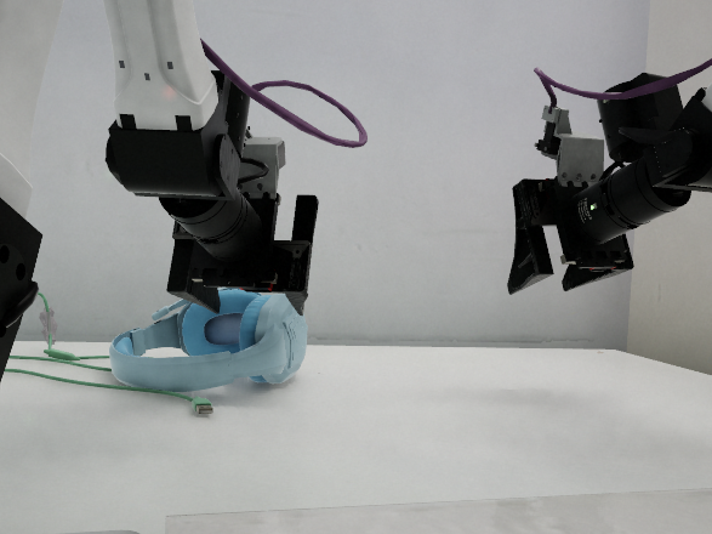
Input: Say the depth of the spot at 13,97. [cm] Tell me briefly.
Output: It's about 31.0 centimeters away.
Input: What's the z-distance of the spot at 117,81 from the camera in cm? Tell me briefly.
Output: Somewhere near 51.5 centimeters.
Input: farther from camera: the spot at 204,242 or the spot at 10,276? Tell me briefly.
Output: The spot at 204,242.
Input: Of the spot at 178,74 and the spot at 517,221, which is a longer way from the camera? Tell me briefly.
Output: The spot at 517,221 is the farther one.
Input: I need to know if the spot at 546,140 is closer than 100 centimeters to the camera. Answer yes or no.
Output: yes
